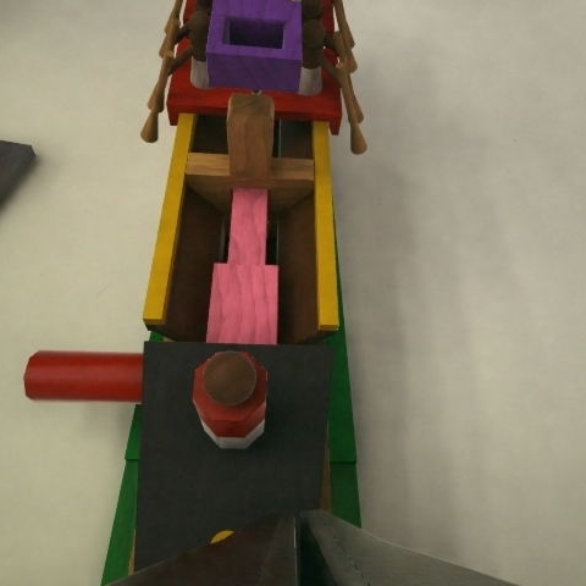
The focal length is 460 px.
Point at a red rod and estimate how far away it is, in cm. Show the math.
Pixel: (39, 380)
Opposite edges: (82, 402), (83, 350)
Span in the image = √((83 - 82)² + (402 - 350)²) = 52 px
Physical span ≈ 1.7 cm
Distance = focal length · physical span / span in the image = 460 · 1.7 / 52 = 15.0 cm
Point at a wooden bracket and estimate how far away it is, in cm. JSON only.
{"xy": [237, 166], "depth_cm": 15.3}
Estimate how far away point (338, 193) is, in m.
0.284
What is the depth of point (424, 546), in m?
0.169
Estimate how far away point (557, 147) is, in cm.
33.3
